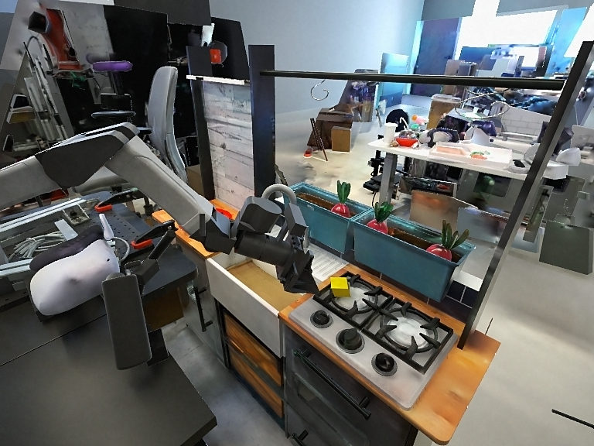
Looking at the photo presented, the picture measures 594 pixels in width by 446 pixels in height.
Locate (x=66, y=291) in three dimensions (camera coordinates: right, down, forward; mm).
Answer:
(-344, 102, 463)

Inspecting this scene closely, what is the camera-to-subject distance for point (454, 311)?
711 millimetres

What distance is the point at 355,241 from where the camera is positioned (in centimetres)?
80.3

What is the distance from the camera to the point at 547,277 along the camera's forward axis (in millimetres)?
1745

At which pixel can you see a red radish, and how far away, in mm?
(384,210), 737 mm

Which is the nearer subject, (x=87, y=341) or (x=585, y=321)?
(x=87, y=341)

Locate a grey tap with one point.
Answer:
(291, 197)

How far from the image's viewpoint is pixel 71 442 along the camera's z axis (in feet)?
1.216

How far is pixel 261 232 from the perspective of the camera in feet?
1.967

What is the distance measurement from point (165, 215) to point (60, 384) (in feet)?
2.567

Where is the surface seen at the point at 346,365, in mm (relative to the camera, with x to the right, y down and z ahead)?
(98, 280, 608)

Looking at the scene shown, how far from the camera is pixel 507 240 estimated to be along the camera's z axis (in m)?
0.510

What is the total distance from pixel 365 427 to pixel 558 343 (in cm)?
121.1

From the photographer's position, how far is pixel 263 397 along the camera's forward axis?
1.052m

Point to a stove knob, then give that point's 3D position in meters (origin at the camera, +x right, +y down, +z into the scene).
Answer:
(346, 337), at (0.099, 0.231, 0.623)

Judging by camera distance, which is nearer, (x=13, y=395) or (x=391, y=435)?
(x=13, y=395)

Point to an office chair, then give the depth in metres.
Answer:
(157, 104), 1.929 metres

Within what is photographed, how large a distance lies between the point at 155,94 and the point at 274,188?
153.2 cm

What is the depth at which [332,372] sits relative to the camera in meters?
0.669

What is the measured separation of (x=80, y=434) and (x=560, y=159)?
79.74 inches

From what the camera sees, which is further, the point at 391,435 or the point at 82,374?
the point at 391,435
